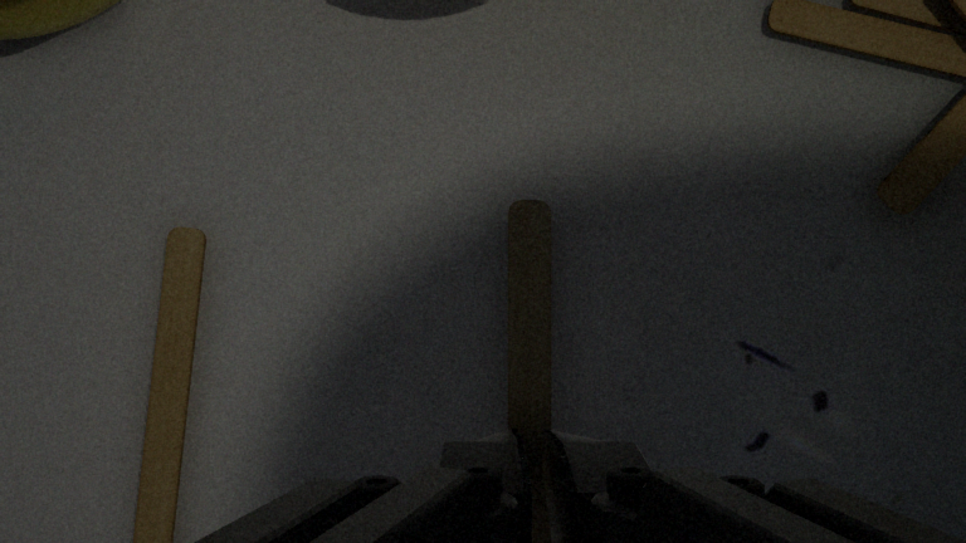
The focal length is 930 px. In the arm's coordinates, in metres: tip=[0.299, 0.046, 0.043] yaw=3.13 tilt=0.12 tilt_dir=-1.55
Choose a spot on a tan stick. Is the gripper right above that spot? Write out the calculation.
Tan stick: pixel (938, 146)
Spot straight below the gripper: (523, 424)
Offset right in the image ≈ 0.095 m
Offset up in the image ≈ 0.063 m
Image right, in the arm's axes = (cos(yaw), sin(yaw)) = (cos(3.13), sin(3.13)) = (-1.000, 0.012)
Image up, in the arm's axes = (-sin(yaw), cos(yaw)) = (-0.012, -1.000)
Move = offset right * image right + offset up * image up = 0.095 * (-1.000, 0.012) + 0.063 * (-0.012, -1.000) = (-0.096, -0.062) m
New position = tip + move = (0.299, 0.046) + (-0.096, -0.062) = (0.203, -0.016) m
Length of the move = sqrt((-0.096)^2 + (-0.062)^2) = 0.114 m
Lined up (within 0.02 m)? 0.114 >= 0.02, so no
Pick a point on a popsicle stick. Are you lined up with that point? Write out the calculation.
Popsicle stick: pixel (818, 30)
Spot straight below the gripper: (523, 424)
Offset right in the image ≈ 0.069 m
Offset up in the image ≈ 0.091 m
Image right, in the arm's axes = (cos(yaw), sin(yaw)) = (cos(3.13), sin(3.13)) = (-1.000, 0.012)
Image up, in the arm's axes = (-sin(yaw), cos(yaw)) = (-0.012, -1.000)
Move = offset right * image right + offset up * image up = 0.069 * (-1.000, 0.012) + 0.091 * (-0.012, -1.000) = (-0.070, -0.090) m
New position = tip + move = (0.299, 0.046) + (-0.070, -0.090) = (0.229, -0.044) m
Length of the move = sqrt((-0.070)^2 + (-0.090)^2) = 0.114 m
Lined up (within 0.02 m)? 0.114 >= 0.02, so no
